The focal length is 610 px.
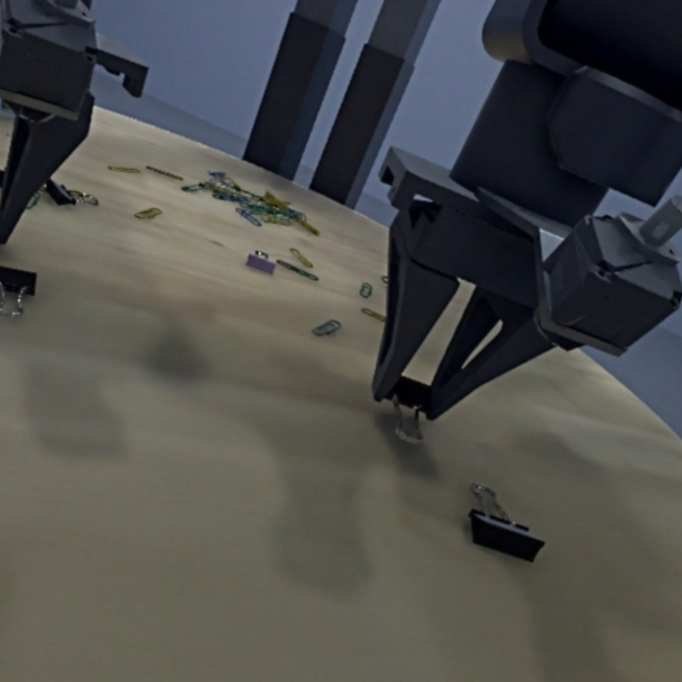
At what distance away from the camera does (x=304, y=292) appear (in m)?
0.410

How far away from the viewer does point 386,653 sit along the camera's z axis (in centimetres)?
17.2

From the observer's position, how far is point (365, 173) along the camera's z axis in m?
0.797

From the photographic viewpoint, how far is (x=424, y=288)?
0.235 m

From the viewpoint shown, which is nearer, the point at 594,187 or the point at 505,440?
the point at 594,187

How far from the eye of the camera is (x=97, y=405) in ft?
0.708

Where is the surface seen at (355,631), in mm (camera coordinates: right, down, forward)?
(4, 84, 175)

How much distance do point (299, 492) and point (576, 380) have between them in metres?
0.326

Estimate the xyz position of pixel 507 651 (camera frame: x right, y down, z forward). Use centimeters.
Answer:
(5.2, 9.8, 19.4)

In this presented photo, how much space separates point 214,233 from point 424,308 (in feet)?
0.807

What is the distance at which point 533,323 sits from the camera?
241 mm

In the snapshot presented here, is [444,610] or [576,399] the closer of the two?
[444,610]

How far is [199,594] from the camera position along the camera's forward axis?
6.40 inches

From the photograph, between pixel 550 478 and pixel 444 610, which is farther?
pixel 550 478

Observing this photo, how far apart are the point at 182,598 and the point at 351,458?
0.108 metres

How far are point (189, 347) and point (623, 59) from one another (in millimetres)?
201

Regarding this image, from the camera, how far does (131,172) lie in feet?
1.613
